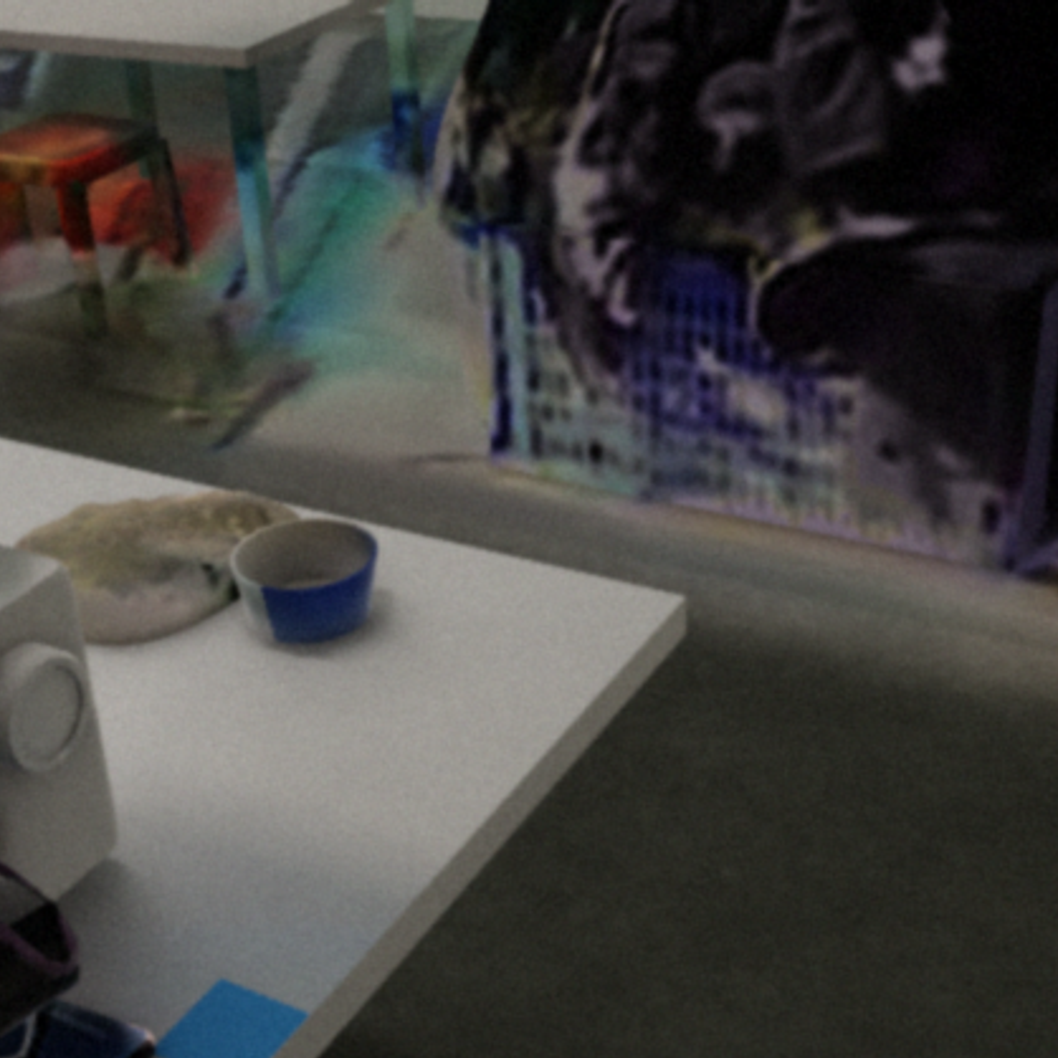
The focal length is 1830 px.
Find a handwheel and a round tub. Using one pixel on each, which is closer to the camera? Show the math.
Handwheel: pixel (34, 684), depth ≈ 107.9 cm
Round tub: pixel (335, 563), depth ≈ 153.0 cm
Depths: 107.9 < 153.0
Closer: handwheel
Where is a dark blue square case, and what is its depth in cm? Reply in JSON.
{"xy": [67, 1036], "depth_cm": 107.9}
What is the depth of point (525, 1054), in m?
2.084
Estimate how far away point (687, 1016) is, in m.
2.113
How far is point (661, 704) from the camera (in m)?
2.658
